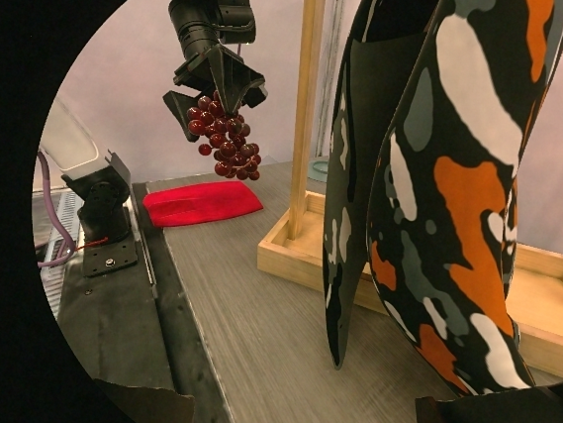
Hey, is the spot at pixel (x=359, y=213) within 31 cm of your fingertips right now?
yes
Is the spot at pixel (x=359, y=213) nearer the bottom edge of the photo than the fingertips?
no
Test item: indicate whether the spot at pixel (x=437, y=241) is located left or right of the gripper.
right
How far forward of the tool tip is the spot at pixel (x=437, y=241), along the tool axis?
43 mm
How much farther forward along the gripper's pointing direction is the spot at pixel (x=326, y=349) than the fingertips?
220 mm
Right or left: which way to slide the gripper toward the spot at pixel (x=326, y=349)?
right
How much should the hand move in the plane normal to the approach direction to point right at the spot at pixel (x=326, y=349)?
29 mm to the right; 121 mm down
